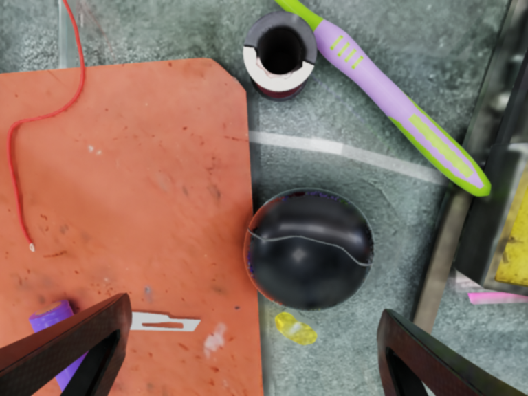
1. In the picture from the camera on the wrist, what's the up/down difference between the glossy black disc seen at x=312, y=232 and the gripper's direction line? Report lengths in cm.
Up 1.9 cm.
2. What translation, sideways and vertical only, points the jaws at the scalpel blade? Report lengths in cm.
Left 5.9 cm, then down 4.5 cm.
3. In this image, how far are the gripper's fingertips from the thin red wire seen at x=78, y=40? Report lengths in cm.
15.2 cm.
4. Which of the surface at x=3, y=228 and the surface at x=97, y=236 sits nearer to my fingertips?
The surface at x=97, y=236.
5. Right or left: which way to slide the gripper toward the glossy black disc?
Right.
